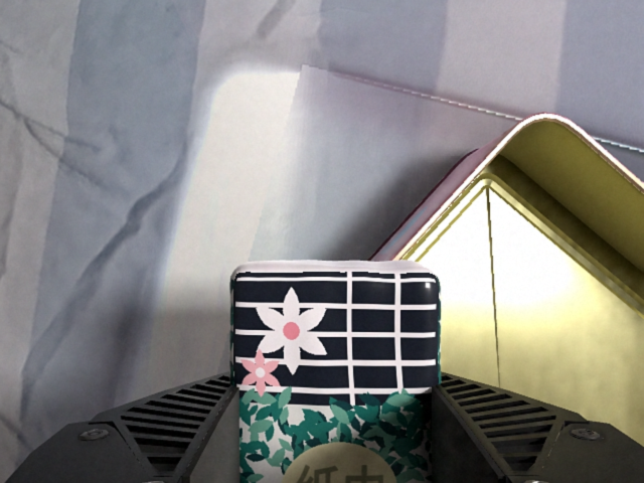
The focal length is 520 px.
1. Give me the range from the camera to the tissue pack seen at (364, 339).
(A) 0.275 m
(B) 0.595 m
(C) 1.288 m
(D) 0.127 m
(D)
2. Is the camera more than 0.2 m away from the point at (368, 474)?
(A) No
(B) Yes
(A)
3. What's the length of the vector from the tissue pack seen at (364, 339) to the point at (531, 476)?
(A) 0.054 m
(B) 0.101 m
(A)
4. 0.13 m: is the point at (615, 343) farther than that from the camera?
(A) Yes
(B) No
(A)
5. Going by depth from the camera, is the point at (500, 424) the nearer one relative to the point at (531, 476)?
(A) Yes
(B) No
(B)
6. 0.07 m: is the point at (249, 452) farther than that from the camera?
(A) Yes
(B) No
(A)
7. The point at (283, 290) further away than the point at (584, 300)?
(A) Yes
(B) No
(B)
8. what is distance between the point at (584, 300) and the point at (283, 290)
(A) 0.188 m
(B) 0.109 m
(A)
